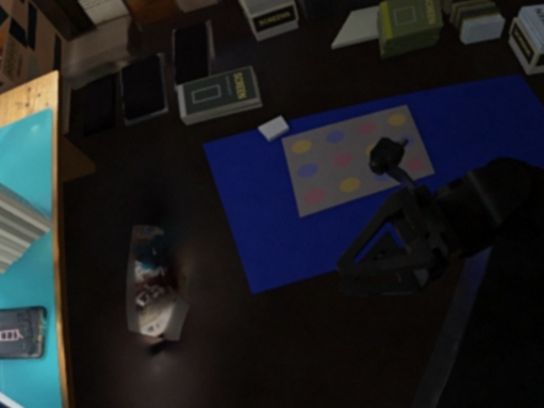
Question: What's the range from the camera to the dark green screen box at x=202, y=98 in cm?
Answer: 97.7

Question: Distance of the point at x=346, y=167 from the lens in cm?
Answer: 90.1

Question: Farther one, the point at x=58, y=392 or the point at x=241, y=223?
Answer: point at x=241, y=223

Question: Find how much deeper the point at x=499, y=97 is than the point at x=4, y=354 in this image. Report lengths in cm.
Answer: 31.3

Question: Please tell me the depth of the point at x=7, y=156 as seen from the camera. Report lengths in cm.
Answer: 74.0

